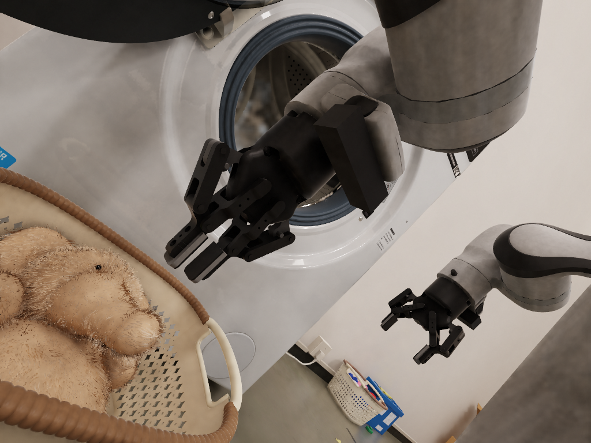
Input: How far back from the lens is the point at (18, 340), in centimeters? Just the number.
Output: 21.2
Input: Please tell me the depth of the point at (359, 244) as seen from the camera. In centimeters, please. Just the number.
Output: 56.8
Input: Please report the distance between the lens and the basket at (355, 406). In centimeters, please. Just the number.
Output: 129.2
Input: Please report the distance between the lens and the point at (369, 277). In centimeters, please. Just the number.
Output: 133.9
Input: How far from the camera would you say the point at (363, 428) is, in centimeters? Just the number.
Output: 136.2
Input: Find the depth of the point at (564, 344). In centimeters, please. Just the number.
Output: 7.3
